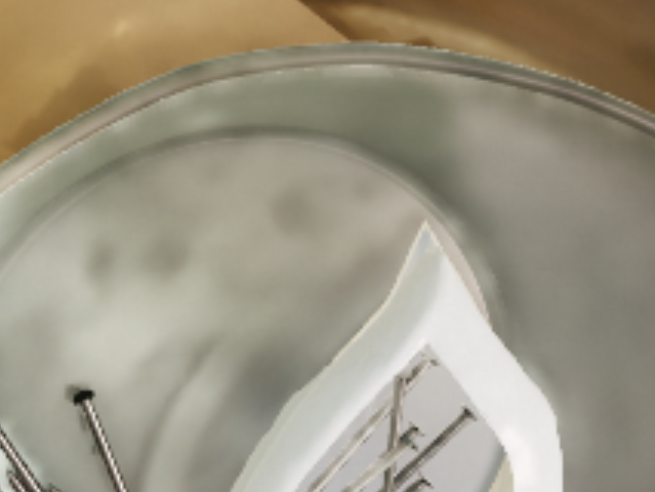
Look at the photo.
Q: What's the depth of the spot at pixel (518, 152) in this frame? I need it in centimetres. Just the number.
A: 24.8
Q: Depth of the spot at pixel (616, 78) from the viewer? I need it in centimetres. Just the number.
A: 29.3
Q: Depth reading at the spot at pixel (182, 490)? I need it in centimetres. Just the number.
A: 29.5
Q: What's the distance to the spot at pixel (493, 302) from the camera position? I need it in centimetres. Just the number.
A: 31.0
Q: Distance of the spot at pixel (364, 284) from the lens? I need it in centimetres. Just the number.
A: 29.5
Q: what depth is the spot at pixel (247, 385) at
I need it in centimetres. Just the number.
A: 29.2
